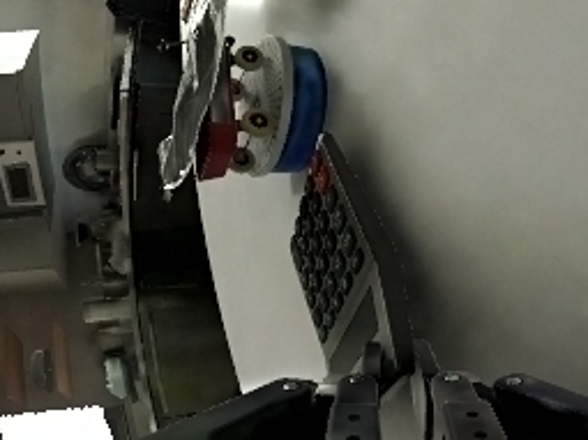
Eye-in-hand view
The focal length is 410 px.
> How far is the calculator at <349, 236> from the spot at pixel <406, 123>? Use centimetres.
approximately 6.0 centimetres
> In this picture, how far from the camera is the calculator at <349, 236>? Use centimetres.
approximately 18.7 centimetres
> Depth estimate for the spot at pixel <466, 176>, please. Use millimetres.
approximately 151 millimetres
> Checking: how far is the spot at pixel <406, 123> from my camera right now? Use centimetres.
approximately 18.5 centimetres
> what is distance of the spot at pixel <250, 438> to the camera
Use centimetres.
approximately 9.2 centimetres
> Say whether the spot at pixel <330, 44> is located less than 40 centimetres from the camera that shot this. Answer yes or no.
yes
